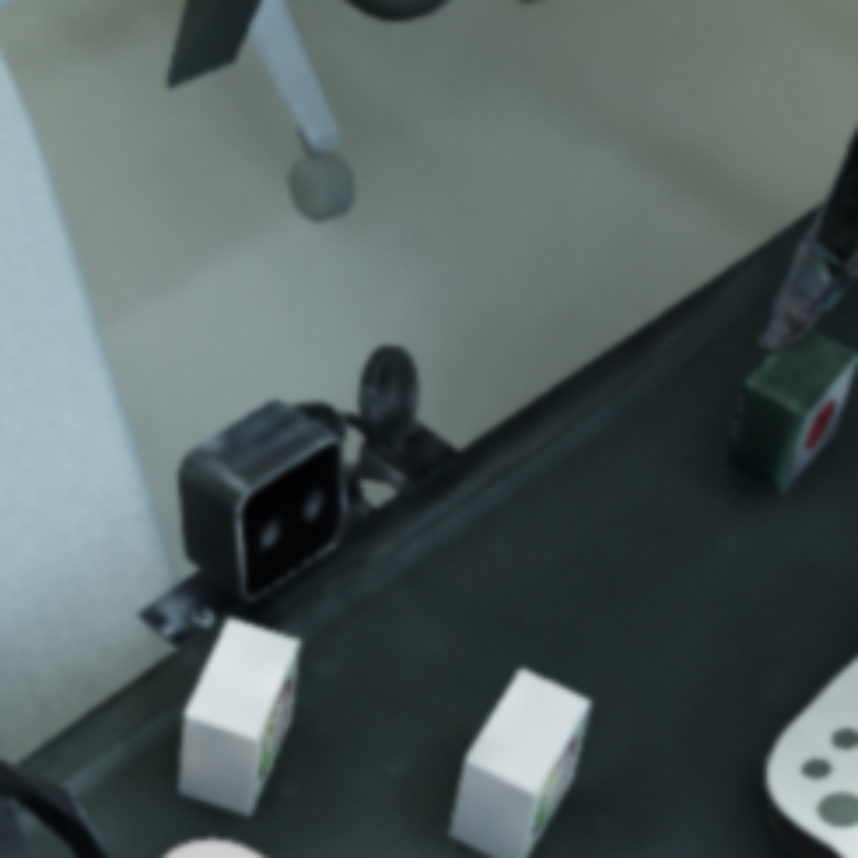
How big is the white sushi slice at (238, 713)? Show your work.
Real size ≈ 5.0 cm
Endpoints: (209, 801), (266, 630)
Size in the image = √((266 - 209)² + (801 - 630)²) = 180 px
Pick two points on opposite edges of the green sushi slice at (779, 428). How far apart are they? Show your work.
Real size ≈ 5.1 cm
Endpoints: (755, 478), (826, 336)
Size in the image = √((826 - 755)² + (478 - 336)²) = 159 px
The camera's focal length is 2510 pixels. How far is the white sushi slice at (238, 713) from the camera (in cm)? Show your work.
Distance = focal length · real size / size in the image = 2510 · 5.0 / 180 = 69.7 cm
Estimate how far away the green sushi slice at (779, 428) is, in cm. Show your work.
Distance = focal length · real size / size in the image = 2510 · 5.1 / 159 = 80.5 cm
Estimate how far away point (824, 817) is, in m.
0.680
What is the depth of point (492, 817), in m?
0.691
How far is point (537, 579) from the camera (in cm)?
78.0
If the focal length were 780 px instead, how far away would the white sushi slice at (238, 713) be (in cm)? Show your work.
Distance = focal length · real size / size in the image = 780 · 5.0 / 180 = 21.7 cm
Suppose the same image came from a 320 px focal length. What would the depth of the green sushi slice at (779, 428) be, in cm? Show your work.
Distance = focal length · real size / size in the image = 320 · 5.1 / 159 = 10.3 cm
